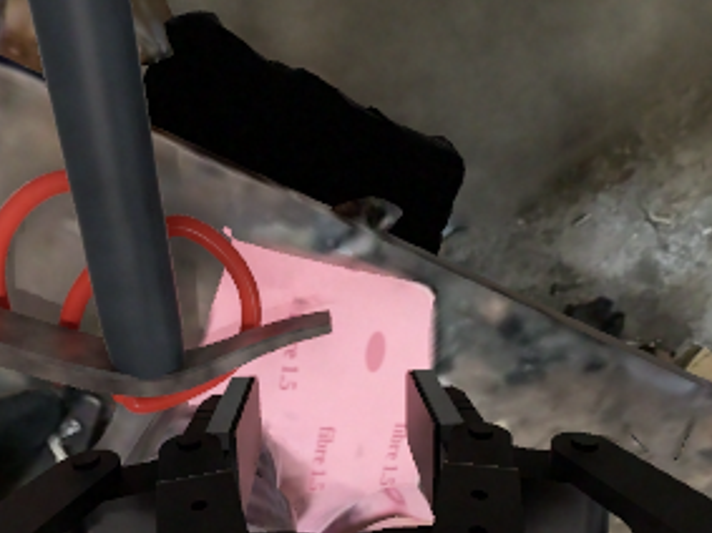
whats closer to the camera pixel (366, 403) or the red handled scissors located at (38, 192)
(A) pixel (366, 403)
(B) the red handled scissors located at (38, 192)
B
Pixel (348, 388) is how far from the camera?
(A) 50.3 cm
(B) 95.6 cm
(C) 26.5 cm
C
How far off is pixel (366, 403) from the red handled scissors located at (38, 192)?
(A) 8.0 cm
(B) 73.4 cm
(C) 35.0 cm
(D) 16.7 cm
D
Depth ordering question: pixel (431, 144) in front of pixel (330, 358) relative to the camera?
(A) Yes
(B) No
B
How far is pixel (293, 355) from me, looking through this camera?
(A) 14.5 cm
(B) 25.5 cm
B
In this picture, how far from the camera is pixel (46, 393)?
(A) 39.3 cm
(B) 24.4 cm
B
What depth does the camera see pixel (111, 214) at?
(A) 29.4 cm
(B) 18.9 cm
(C) 12.1 cm
(D) 45.9 cm
B
Could you tell me how far apart pixel (46, 393) and pixel (111, 214) really are?
(A) 21.3 cm
(B) 80.9 cm
(C) 10.9 cm
(D) 41.5 cm
C
